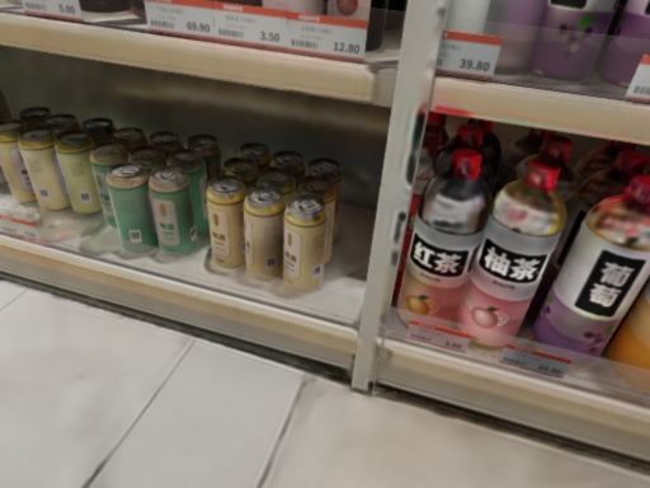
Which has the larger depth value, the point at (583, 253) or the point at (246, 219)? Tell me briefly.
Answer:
The farther one is the point at (246, 219).
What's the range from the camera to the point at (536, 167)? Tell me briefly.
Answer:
About 52.7 cm from the camera.
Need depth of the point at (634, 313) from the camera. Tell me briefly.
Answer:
Close to 60.6 cm.
